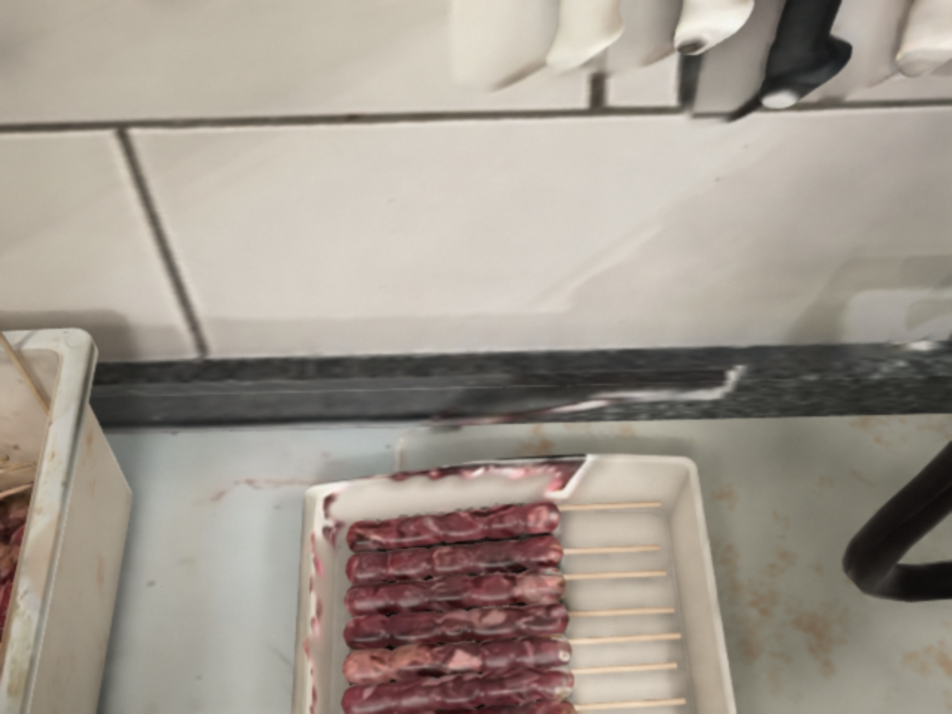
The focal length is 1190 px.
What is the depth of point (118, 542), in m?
0.822
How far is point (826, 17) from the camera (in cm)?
59.0
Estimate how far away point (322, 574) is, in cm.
79.5
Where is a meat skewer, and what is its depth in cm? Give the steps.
Position in the image: (451, 565)
Opposite edges: (345, 569), (615, 545)
Size in the image = √((615 - 345)² + (569 - 545)²) = 271 px
Actual size ≈ 18.5 cm
Depth = focal length · actual size / size in the image = 1190 · 18.5 / 271 = 81.2 cm
